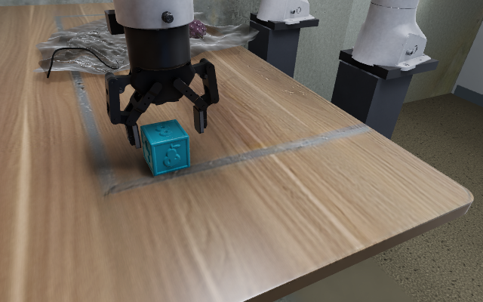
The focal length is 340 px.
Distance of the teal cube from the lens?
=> Roughly 0.466 metres from the viewpoint.
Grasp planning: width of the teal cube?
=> 0.069 metres or so.
